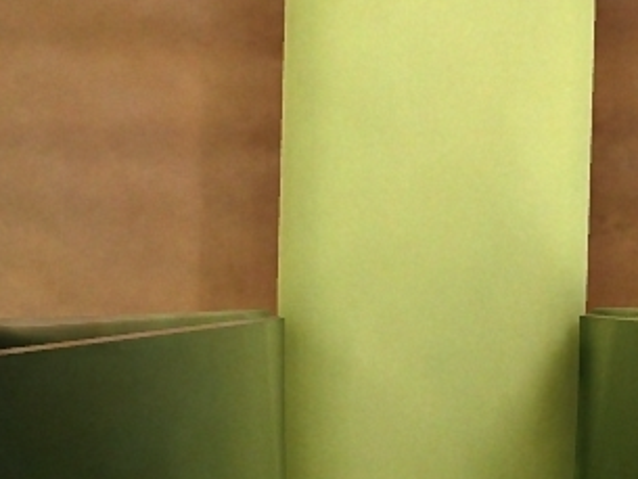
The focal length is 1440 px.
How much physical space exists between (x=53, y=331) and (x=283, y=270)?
0.05 meters

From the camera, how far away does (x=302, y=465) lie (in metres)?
0.09

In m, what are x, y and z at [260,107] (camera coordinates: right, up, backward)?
(-0.005, 0.012, -0.127)

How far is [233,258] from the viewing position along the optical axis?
0.421ft

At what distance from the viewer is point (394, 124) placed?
3.51 inches

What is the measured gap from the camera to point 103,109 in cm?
12.8

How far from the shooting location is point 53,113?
12.8cm

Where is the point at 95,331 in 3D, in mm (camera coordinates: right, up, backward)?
(-7, -3, -46)

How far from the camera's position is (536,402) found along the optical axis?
3.59 inches

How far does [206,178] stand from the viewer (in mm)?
128

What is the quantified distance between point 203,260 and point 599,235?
3.5 centimetres

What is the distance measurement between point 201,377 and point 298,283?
0.03 m

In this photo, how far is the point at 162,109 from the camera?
12.8 cm

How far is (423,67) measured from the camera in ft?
0.29

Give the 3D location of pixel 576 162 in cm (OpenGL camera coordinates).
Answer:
(1.6, 0.5, -9.1)
